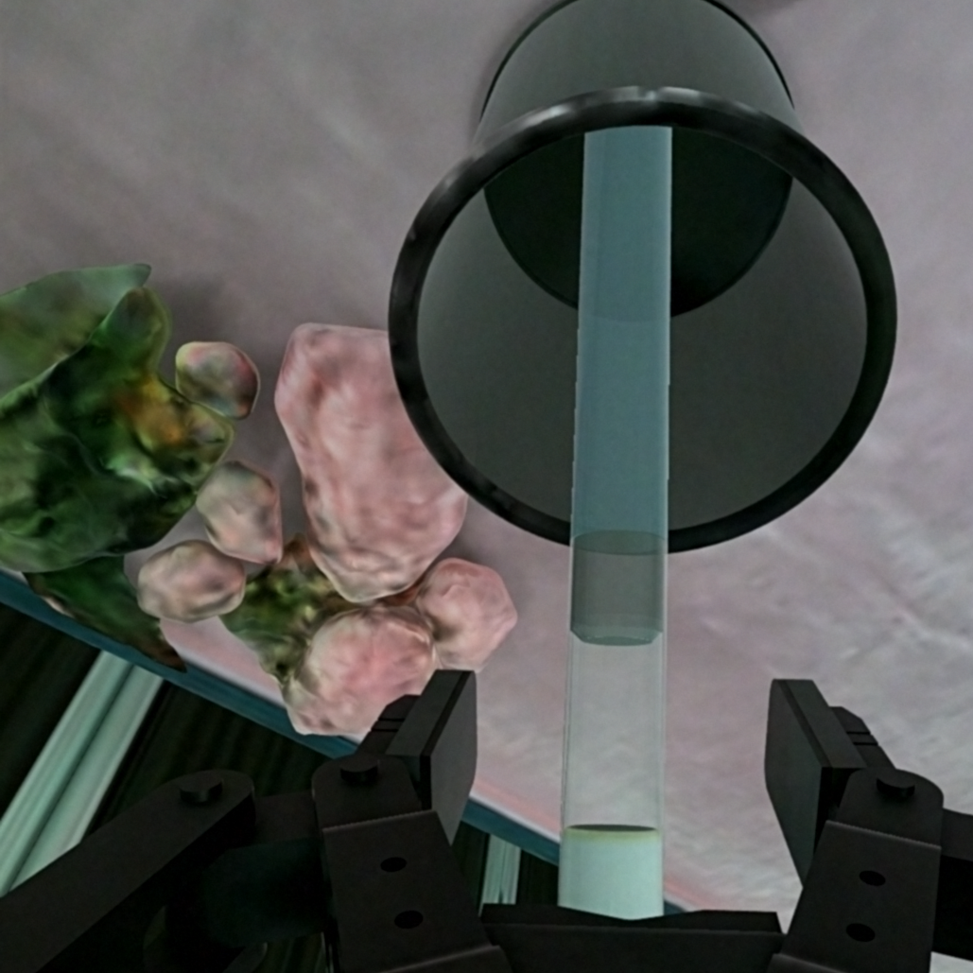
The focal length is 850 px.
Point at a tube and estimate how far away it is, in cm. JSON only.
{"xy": [609, 467], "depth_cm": 16.4}
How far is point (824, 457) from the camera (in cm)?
16.6
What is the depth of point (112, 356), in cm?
21.9
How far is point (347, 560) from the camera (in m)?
0.244
